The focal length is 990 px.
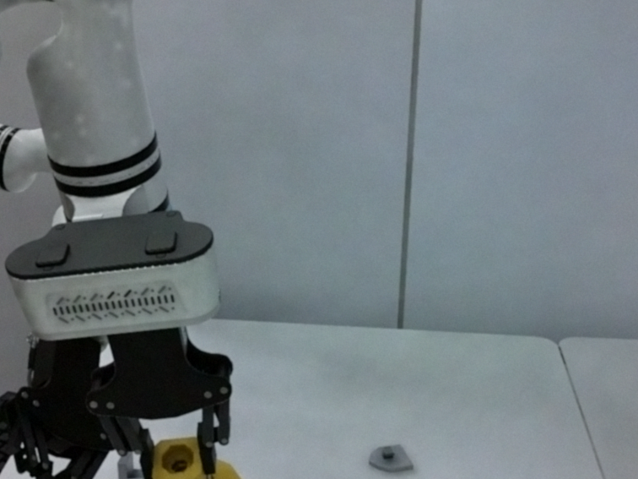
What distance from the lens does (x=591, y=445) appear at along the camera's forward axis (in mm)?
1053

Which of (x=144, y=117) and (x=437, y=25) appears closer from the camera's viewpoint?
(x=144, y=117)

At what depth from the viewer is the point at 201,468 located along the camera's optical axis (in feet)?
2.03

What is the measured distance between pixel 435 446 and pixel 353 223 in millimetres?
334

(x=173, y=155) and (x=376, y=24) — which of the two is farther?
(x=173, y=155)

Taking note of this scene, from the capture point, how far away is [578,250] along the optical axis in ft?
4.12

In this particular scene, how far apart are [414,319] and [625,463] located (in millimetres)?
359

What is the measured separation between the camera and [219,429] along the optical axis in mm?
609

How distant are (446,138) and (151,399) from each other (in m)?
0.71

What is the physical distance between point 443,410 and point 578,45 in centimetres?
44.5

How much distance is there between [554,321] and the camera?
1.29 m

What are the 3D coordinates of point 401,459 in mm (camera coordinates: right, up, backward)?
(83, -223, -1005)

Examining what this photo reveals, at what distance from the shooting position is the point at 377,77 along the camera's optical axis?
3.906 feet

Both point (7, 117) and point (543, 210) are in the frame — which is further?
point (7, 117)

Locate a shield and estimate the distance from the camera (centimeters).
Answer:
(401, 461), 100.1 centimeters

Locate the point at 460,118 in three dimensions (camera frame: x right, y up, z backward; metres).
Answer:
(0.168, 0.144, -1.202)

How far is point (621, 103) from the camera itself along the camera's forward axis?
1.18 metres

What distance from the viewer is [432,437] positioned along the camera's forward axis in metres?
1.06
